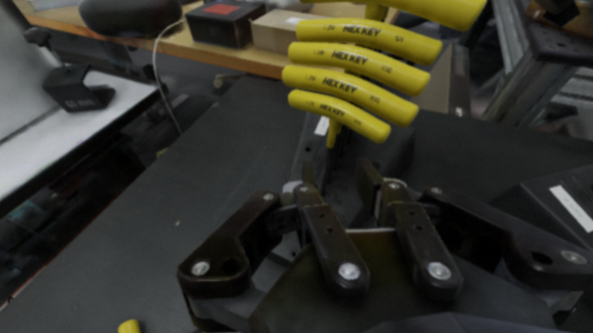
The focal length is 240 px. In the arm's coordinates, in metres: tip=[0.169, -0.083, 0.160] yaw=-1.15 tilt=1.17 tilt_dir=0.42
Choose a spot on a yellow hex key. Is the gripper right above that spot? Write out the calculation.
Yellow hex key: at (367, 36)
Going straight down, the gripper lands at: (323, 227)
Error right in the picture ≈ 0.027 m
Error up in the picture ≈ 0.070 m
Picture right, in the arm's axes = (cos(yaw), sin(yaw)) = (cos(-1.15), sin(-1.15)) = (0.408, -0.913)
Picture up, in the arm's axes = (-sin(yaw), cos(yaw)) = (0.913, 0.408)
Move = error right · picture right + error up · picture up = 0.027 · (0.408, -0.913) + 0.070 · (0.913, 0.408) = (0.075, 0.004) m
New position = tip + move = (0.169, -0.083) + (0.075, 0.004) = (0.244, -0.079) m
Distance to move = √(0.075² + 0.004²) = 0.075 m
Lined up (within 0.02 m)? 0.075 ≥ 0.02, so no
